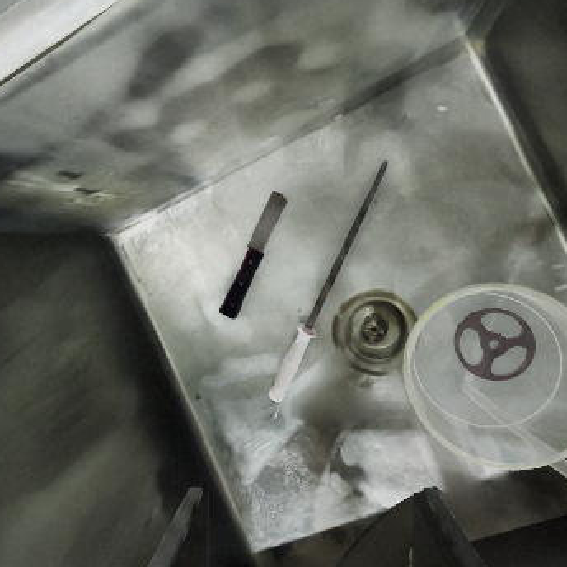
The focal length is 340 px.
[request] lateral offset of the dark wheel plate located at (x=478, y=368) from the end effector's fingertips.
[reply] 0.242 m right.
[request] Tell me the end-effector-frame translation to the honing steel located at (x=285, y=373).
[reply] 0.020 m left, then 0.090 m down, then 0.384 m forward.
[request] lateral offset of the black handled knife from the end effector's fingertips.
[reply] 0.069 m left.
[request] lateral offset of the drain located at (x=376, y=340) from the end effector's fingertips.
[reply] 0.121 m right.
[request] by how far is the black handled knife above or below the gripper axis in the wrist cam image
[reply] 0.067 m up.
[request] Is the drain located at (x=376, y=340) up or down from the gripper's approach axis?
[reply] Down.
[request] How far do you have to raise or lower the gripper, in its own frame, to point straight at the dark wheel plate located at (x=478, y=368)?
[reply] 0.072 m down.
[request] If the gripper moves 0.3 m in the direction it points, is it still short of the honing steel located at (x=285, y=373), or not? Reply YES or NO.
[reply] YES.
